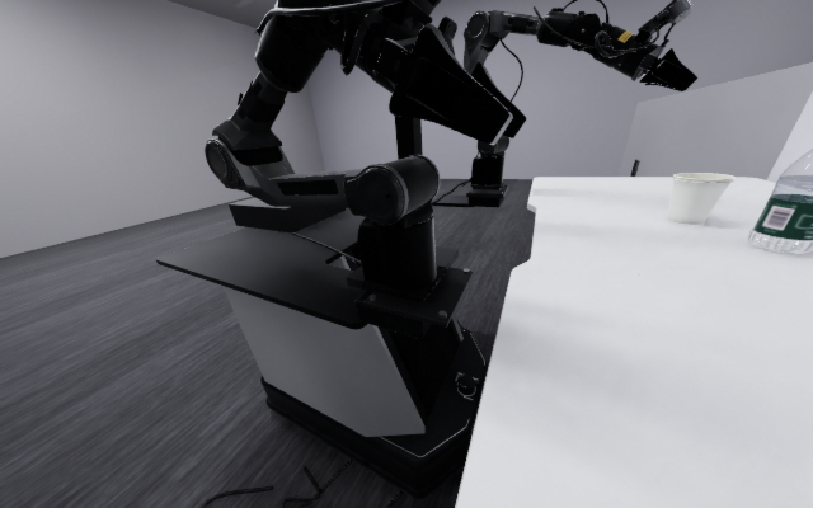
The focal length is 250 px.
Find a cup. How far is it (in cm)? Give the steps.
Location: (689, 202)
Opposite edges: (698, 224), (701, 181)
Apparent size = √((701 - 698)² + (224 - 181)²) = 43 px
Physical size ≈ 8.4 cm
Distance from the camera = focal length · physical size / apparent size = 250 · 8.4 / 43 = 48.8 cm
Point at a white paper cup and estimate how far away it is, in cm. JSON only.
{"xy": [685, 175], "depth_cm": 50.7}
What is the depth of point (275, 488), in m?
0.772
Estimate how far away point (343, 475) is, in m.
0.788
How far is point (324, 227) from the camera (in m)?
0.716
